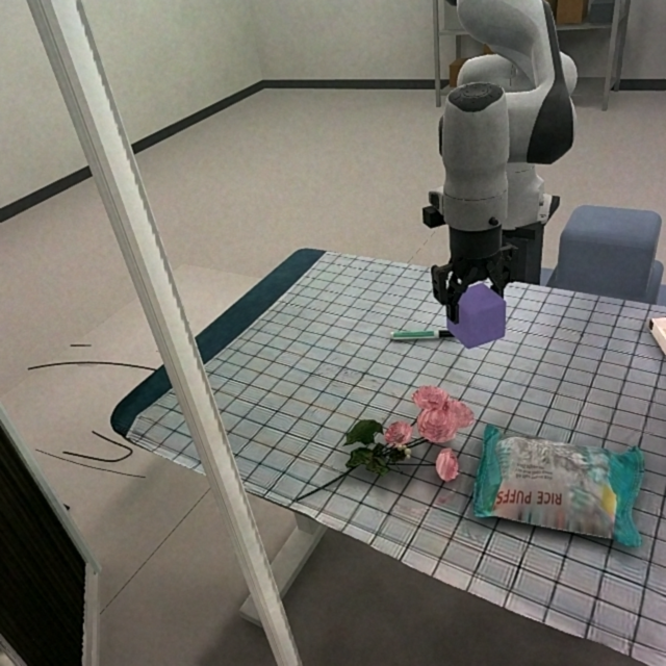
extra depth of the spot at [507, 67] over the purple cube at [480, 312]: 393 millimeters
the snack bag at [558, 468] z-depth: 861 millimeters
distance camera to the pink flower bouquet at [437, 419]: 909 millimeters
the spot at [544, 405]/the spot at [608, 301] farther from lens: The spot at [608, 301]
